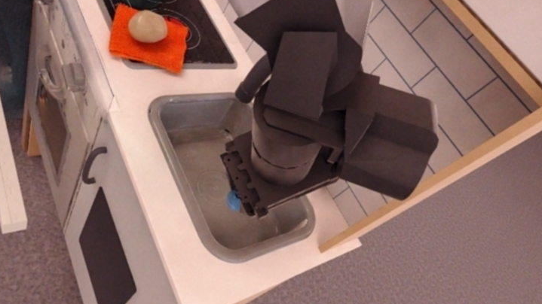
Query: Is the point at (514, 97) further back in the scene than the toy potato at (154, 23)?
Result: no
Query: I'd like the distance from the camera to the toy oven door at (65, 168). Reply in plain English.
Result: Around 66.0 cm.
Query: So how far away from us is the oven knob at (78, 83) in this picture? Reply in plain English.
Result: Looks like 51.8 cm.
Query: How far into the scene is the point at (267, 281), counting from the camera? Reply in plain English.
Result: 43.6 cm or so.
Query: dist the point at (353, 266) to the oven knob at (78, 83)? Reply in plain English.
Result: The distance is about 117.9 cm.
